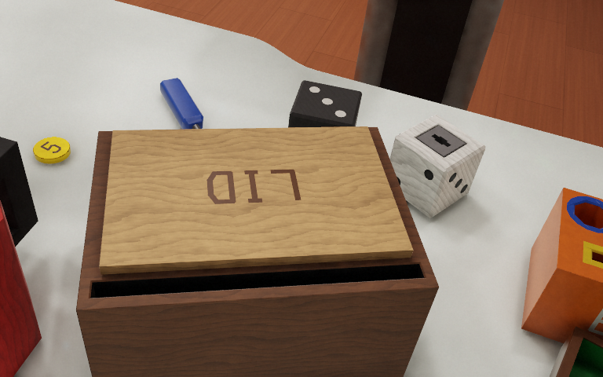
Operator: How long does the lid measure from end to end?
A. 150 millimeters
B. 458 millimeters
C. 801 millimeters
D. 262 millimeters
Robot: A. 150 millimeters
